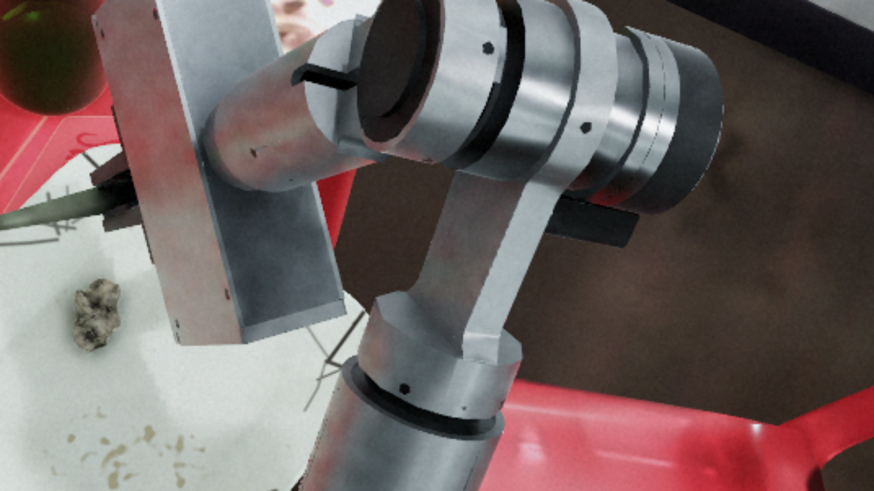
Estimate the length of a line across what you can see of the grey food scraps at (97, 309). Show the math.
Real span ~ 4.0 cm
Endpoints: (97, 278), (97, 349)
Apparent span = 349 - 278 = 71 px
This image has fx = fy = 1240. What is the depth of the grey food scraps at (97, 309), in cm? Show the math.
Distance = focal length * real span / apparent span = 1240 * 4.0 / 71 = 69.9 cm
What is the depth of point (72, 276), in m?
0.683
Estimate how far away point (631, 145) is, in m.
0.338
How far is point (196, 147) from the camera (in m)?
0.446
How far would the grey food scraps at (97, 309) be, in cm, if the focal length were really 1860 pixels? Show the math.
Distance = focal length * real span / apparent span = 1860 * 4.0 / 71 = 104.8 cm
